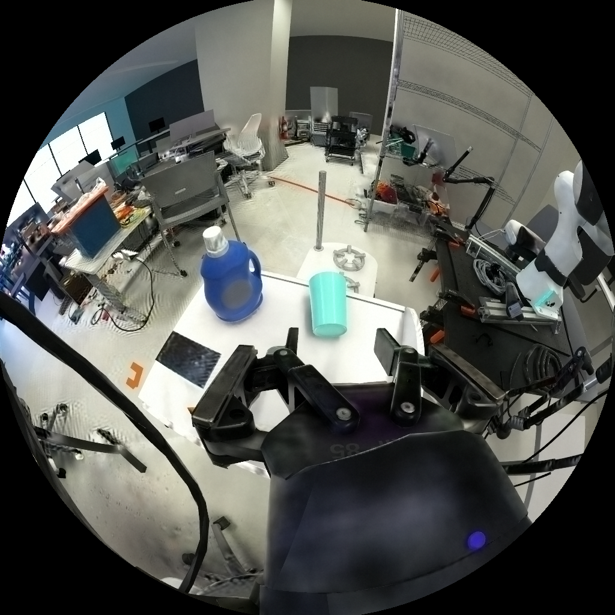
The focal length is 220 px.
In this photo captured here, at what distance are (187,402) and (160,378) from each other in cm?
5.4

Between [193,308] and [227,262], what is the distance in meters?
0.130

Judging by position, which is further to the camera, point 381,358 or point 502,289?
point 502,289

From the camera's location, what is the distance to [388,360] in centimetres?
13.8

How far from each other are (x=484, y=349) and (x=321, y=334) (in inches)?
16.55

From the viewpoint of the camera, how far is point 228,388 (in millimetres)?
80

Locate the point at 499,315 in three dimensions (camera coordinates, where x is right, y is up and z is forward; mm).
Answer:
(463, -19, 371)

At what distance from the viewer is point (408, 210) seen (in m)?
1.565

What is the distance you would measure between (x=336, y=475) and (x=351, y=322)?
244mm

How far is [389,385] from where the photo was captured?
0.093m

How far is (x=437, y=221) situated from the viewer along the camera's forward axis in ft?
2.168

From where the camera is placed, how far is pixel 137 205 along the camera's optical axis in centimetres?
104.0

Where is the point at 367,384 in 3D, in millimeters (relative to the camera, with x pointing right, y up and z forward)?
(29, -37, 95)

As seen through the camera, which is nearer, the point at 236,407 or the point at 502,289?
the point at 236,407

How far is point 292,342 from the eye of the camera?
0.137m

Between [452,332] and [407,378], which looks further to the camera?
[452,332]

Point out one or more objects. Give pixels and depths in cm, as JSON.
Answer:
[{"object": "blue box", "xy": [88, 229], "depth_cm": 65.9}, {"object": "blue bottle", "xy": [231, 277], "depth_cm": 20.9}, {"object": "teal cup", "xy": [323, 321], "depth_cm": 23.0}]

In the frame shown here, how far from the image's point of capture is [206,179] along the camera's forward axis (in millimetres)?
1054
